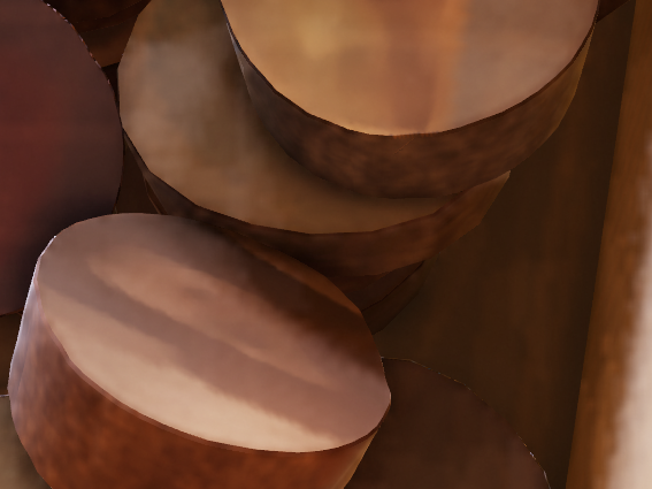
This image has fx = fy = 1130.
Distance from the wooden disc at pixel (162, 320) to the spot at pixel (518, 364)? A rough figure will do. Don't use digits.
Four inches
From where this photo was taken, how far away is the wooden disc at pixel (162, 320)? A rough figure will do. Don't use digits.
Six inches
Is the spot at pixel (388, 258) less than 3 inches out from the lens? Write 1 for yes and 0 for no.
0
Is the spot at pixel (133, 82) less than 10 inches out from the lens? Write 1 for yes and 0 for no.
1
I'd like the distance from the camera to the spot at pixel (386, 374). A rough figure will do. Don't use digits.
Seven inches
So how far is the spot at pixel (220, 285) from the spot at pixel (550, 14)? A rough figure will do. Don't use digits.
Two inches
How far away does the spot at pixel (220, 285) sit from the point where this was shot? A rough figure will do. Don't use digits.
Six inches
Determine whether the spot at pixel (6, 364) or the spot at pixel (518, 364) is closer to the camera.
The spot at pixel (6, 364)
